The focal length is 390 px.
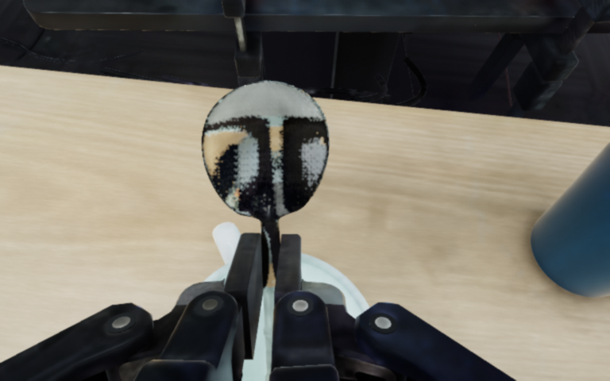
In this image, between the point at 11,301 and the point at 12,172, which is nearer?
the point at 11,301

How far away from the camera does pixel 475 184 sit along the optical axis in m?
0.283

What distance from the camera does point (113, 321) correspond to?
85 millimetres

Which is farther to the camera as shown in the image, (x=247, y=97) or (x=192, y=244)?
(x=192, y=244)

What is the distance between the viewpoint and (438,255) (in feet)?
0.839

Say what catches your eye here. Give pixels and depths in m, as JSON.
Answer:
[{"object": "silver spoon", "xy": [286, 139], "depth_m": 0.113}]

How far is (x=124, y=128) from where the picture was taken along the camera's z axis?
0.988 ft

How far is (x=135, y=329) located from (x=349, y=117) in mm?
255

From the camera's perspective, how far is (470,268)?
0.252 m

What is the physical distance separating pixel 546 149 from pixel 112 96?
345 mm

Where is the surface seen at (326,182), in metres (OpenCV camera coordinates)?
(0.015, -0.006, 0.281)

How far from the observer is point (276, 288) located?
101 mm

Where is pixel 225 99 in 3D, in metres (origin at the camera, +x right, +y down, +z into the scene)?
(-0.019, -0.022, 0.093)

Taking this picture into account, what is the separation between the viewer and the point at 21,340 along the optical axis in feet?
0.742

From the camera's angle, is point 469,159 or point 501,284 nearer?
point 501,284

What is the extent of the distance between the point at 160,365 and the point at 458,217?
0.792ft

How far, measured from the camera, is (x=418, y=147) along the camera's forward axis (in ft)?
0.977

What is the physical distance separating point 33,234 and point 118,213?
0.054 meters
